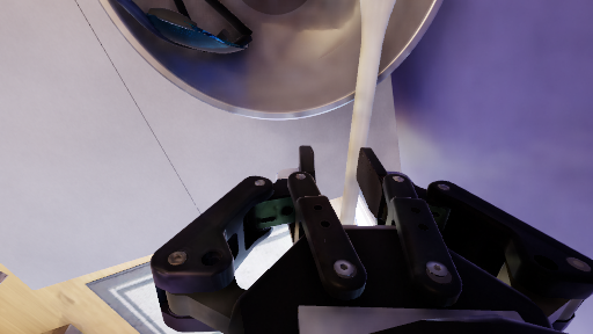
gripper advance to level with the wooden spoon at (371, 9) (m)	0.015
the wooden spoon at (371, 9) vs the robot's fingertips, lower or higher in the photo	higher
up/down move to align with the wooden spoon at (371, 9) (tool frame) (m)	up: 0.081
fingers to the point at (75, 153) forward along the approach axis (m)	0.077
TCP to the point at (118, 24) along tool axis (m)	0.011
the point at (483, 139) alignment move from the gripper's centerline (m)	right: 0.113, then up: 0.000
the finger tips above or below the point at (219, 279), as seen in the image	above
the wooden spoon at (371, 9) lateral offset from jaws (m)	right: 0.017
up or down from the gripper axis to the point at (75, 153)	down
